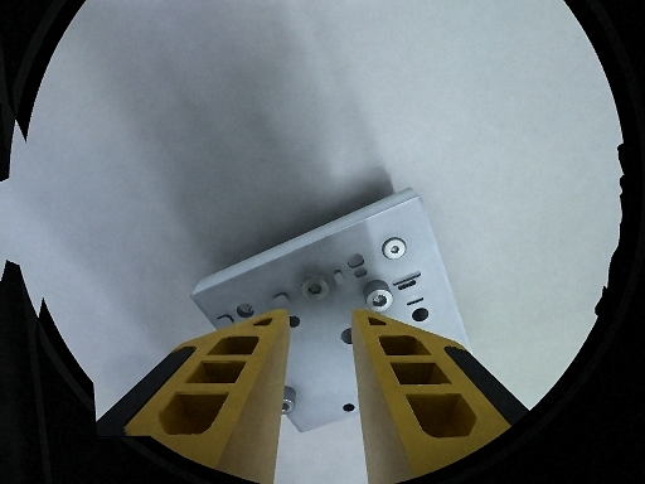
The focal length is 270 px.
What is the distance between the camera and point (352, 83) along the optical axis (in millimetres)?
130

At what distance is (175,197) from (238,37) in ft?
0.28

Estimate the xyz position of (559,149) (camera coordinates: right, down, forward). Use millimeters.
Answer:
(127, -50, 144)

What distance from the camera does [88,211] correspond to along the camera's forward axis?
0.505 feet

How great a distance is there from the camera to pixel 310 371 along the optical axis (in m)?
0.15

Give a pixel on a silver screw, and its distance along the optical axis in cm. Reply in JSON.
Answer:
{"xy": [388, 248], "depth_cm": 11.9}

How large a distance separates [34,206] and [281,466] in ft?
0.94

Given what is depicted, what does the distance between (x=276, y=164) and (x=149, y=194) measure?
0.07 m

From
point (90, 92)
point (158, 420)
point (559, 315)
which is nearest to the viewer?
point (158, 420)

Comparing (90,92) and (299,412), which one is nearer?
(90,92)

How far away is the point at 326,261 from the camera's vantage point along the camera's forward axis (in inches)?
4.88

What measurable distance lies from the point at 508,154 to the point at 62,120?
0.756 feet

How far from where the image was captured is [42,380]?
12 millimetres

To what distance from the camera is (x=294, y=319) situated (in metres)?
0.14

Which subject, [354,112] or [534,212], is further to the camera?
[534,212]

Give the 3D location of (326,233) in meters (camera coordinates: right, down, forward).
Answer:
(0.002, -0.004, 0.120)

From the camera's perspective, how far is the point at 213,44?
0.12 metres

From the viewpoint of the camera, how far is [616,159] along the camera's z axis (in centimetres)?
14.7
